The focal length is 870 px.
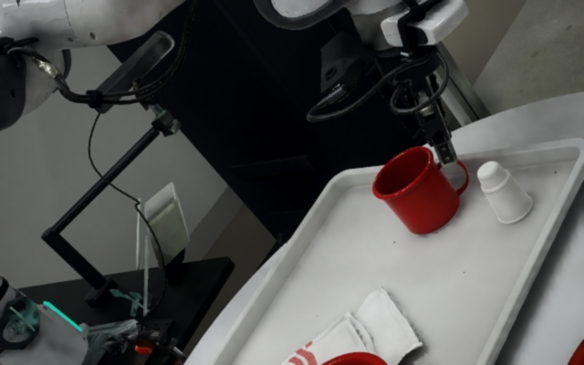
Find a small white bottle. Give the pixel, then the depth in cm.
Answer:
(492, 182), 100.2 cm

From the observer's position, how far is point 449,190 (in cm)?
110.3

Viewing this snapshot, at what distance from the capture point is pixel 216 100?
2.506 meters

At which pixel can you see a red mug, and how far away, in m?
(425, 183), 1.077 m

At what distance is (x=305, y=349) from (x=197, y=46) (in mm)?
1427

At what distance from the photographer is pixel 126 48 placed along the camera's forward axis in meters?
2.580

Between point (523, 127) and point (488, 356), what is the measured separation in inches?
16.51

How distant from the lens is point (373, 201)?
49.83 inches

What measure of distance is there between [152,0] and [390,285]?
0.452m

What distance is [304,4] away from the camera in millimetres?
951

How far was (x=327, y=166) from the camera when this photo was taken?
242.8cm

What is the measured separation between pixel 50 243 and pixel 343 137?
3.342ft

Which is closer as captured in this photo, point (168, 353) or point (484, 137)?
point (484, 137)

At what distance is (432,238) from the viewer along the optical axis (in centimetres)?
110.4

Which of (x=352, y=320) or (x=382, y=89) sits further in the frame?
(x=382, y=89)

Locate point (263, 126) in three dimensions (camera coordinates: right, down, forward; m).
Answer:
(-0.081, -0.159, 2.464)

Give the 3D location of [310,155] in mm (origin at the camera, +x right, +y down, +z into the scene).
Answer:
(52, -75, 2434)

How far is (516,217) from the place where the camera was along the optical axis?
1.017 meters

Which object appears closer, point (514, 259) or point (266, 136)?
point (514, 259)
